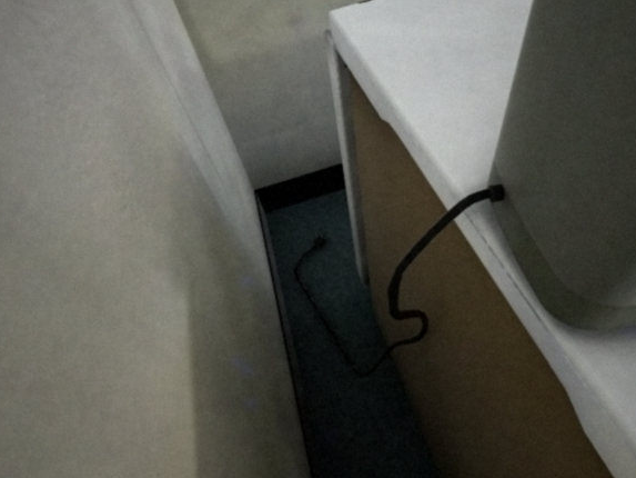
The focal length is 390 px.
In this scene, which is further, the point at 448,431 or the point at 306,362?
the point at 306,362

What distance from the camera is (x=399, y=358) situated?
0.75 meters

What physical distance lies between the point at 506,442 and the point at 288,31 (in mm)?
789

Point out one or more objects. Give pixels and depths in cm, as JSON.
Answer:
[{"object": "black power cord", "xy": [431, 233], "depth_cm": 21.2}]

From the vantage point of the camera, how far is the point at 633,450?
0.501ft

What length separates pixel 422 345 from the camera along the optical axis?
508 mm

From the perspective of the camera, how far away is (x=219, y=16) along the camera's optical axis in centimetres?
74.5

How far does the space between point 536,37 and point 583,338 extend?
131 mm

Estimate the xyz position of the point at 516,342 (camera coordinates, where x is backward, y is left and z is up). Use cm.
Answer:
(-24.0, -12.2, -6.4)

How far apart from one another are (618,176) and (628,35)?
0.04 m

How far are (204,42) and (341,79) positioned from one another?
0.45 meters

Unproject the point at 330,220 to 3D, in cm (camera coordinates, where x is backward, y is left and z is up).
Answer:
(-112.2, -3.6, 5.2)

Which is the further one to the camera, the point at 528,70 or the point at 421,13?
the point at 421,13

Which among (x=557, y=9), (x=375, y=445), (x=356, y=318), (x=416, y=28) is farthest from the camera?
(x=356, y=318)

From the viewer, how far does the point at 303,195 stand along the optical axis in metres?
1.16

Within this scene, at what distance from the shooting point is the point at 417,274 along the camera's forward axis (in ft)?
1.37

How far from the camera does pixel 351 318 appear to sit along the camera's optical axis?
936 mm

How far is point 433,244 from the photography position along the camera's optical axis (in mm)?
336
